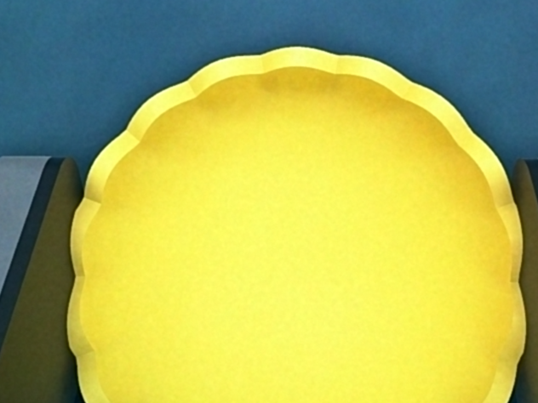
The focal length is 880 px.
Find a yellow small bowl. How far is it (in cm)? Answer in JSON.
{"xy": [386, 225], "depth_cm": 10.3}
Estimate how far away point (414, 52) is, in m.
0.11
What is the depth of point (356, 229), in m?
0.10
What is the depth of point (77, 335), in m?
0.09
